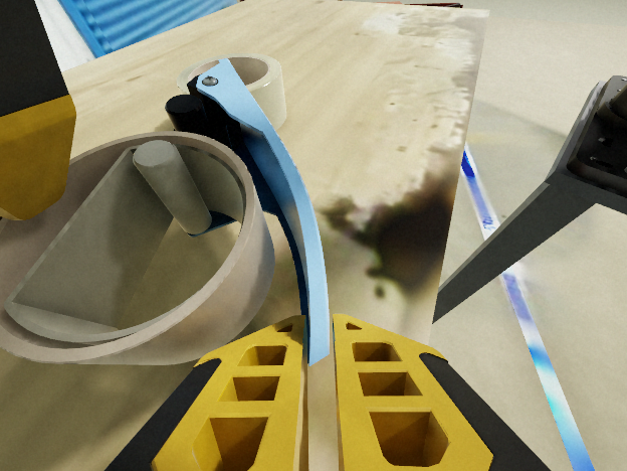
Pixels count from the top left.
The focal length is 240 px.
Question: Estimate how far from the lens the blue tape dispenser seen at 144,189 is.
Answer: about 4 in

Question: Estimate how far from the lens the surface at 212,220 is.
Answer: about 5 in

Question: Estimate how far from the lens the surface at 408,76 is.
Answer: about 12 in

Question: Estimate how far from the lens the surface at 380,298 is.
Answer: about 6 in

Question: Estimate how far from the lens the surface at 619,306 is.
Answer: about 34 in

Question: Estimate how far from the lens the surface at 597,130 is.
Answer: about 8 in

